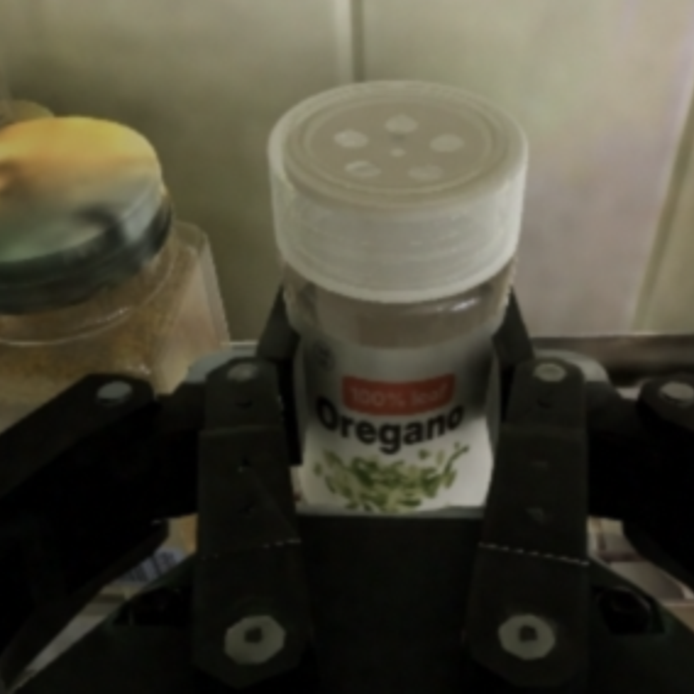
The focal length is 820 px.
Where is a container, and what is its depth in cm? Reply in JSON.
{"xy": [343, 211], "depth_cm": 12.2}
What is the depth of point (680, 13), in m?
0.19
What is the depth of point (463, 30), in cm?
18.8
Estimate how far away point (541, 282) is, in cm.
23.9
